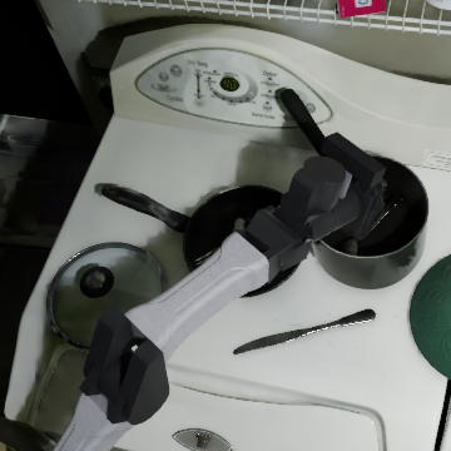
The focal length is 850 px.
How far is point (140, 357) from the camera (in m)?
0.96
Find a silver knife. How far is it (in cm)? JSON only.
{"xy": [348, 320], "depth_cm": 131.2}
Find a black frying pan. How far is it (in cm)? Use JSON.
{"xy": [237, 203], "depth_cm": 142.6}
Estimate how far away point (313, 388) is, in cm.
127.2
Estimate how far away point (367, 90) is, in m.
1.43
